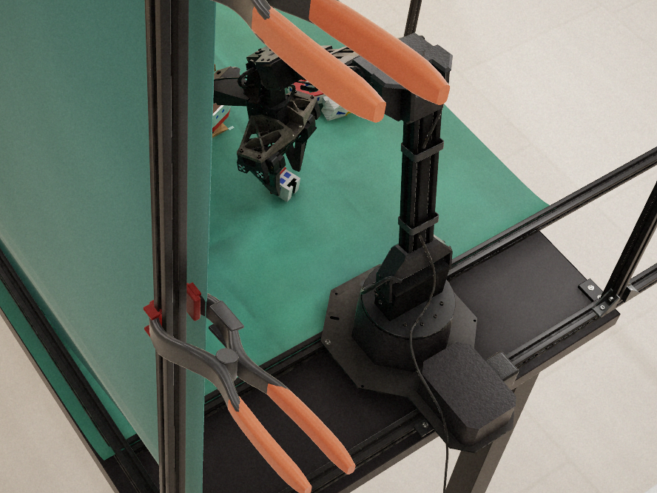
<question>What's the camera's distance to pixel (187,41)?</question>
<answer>74.8 centimeters</answer>
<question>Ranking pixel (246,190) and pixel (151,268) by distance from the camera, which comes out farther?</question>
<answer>pixel (246,190)</answer>
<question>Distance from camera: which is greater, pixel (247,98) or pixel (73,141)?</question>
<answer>pixel (247,98)</answer>
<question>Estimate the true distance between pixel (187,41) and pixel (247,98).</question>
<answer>93.9 centimeters</answer>
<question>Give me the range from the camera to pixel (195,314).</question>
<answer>101.2 centimeters</answer>
